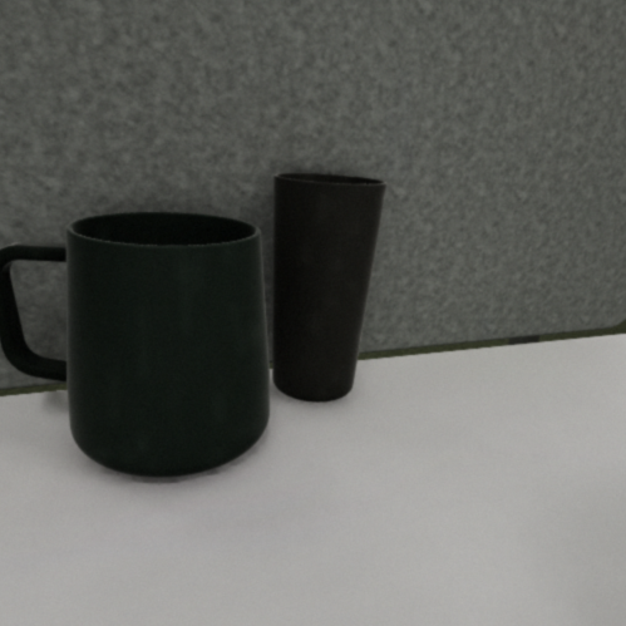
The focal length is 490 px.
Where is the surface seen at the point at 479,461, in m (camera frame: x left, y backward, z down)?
(-0.100, -0.297, 0.090)

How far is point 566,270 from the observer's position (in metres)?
0.492

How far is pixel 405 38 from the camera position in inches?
13.94

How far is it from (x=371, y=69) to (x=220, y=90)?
0.109 metres

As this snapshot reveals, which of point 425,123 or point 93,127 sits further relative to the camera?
point 425,123

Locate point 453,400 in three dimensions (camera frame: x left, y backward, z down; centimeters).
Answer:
(-10.4, -36.7, 6.6)

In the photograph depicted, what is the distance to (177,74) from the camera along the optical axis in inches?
12.05

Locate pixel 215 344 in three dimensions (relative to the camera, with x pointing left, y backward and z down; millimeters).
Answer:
(49, -240, 16)

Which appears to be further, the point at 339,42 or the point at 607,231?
the point at 607,231

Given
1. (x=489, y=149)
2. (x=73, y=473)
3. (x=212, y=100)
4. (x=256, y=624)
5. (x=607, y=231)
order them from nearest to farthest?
(x=256, y=624), (x=73, y=473), (x=212, y=100), (x=489, y=149), (x=607, y=231)

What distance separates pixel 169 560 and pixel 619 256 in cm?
50.9

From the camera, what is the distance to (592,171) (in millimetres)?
461

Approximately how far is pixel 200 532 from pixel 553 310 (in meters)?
0.421

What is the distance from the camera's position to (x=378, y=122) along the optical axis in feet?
1.203

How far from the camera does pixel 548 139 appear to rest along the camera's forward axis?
431 mm

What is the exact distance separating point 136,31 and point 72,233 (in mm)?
140

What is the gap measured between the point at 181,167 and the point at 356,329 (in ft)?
0.519

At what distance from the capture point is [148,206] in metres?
0.324

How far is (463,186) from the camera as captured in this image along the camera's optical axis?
0.414m

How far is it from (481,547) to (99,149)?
30.7cm

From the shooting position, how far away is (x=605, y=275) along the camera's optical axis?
0.516 meters

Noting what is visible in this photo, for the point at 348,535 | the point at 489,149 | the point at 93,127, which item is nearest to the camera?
the point at 348,535

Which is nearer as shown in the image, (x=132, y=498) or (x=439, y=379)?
(x=132, y=498)
